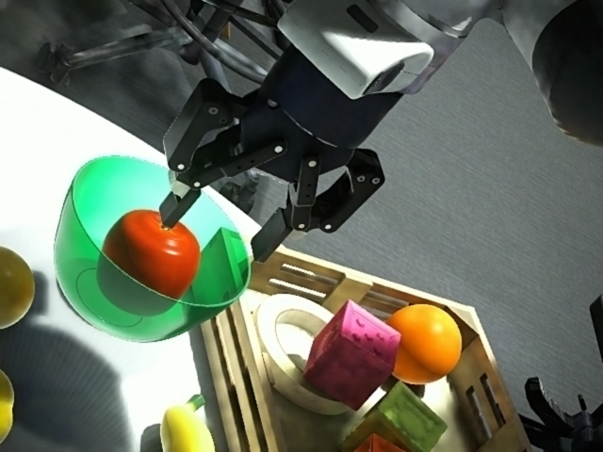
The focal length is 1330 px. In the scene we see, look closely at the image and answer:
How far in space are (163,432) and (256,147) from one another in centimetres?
22.3

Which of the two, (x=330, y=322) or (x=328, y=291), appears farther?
(x=328, y=291)

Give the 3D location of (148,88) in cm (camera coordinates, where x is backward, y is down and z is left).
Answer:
(-275.6, -28.6, 31.8)

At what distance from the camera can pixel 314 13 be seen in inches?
28.49

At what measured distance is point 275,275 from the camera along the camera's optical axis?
111.8 centimetres

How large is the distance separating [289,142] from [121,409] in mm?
244

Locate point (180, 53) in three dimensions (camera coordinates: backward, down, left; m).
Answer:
(-2.713, -0.353, 0.247)

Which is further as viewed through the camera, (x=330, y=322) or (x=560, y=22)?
(x=330, y=322)

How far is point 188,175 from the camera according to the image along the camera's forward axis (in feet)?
2.734

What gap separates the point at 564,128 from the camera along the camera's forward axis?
0.752 metres

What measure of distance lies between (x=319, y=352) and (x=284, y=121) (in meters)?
0.294

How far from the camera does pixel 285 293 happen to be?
113.7cm

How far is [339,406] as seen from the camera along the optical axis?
1059 millimetres

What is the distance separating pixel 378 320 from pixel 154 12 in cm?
175.5

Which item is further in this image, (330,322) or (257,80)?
(257,80)

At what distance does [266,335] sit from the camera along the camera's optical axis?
1.058 metres

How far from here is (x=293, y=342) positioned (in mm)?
1106
